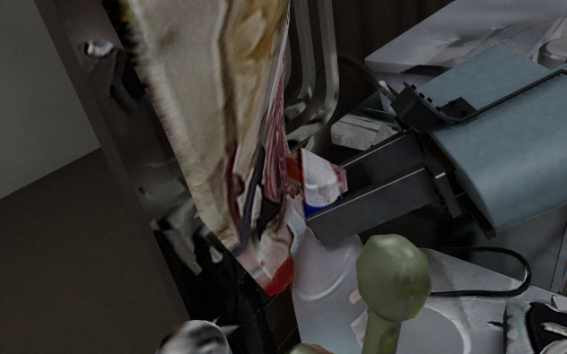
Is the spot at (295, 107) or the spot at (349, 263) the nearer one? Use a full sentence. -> When the spot at (295, 107) and the spot at (349, 263) are compared by distance to the camera, the closer is the spot at (349, 263).
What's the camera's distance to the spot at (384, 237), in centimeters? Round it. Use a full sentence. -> The spot at (384, 237) lies at roughly 18 cm from the camera.
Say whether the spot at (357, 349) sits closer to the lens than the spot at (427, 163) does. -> nope
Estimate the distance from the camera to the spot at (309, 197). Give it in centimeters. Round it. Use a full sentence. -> The camera sees the spot at (309, 197) at a depth of 30 cm.
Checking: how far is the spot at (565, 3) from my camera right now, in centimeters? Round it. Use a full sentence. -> The spot at (565, 3) appears at a camera distance of 73 cm.
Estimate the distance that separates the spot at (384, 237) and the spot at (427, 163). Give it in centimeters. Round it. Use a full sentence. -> The Euclidean distance from the spot at (384, 237) to the spot at (427, 163) measures 11 cm.
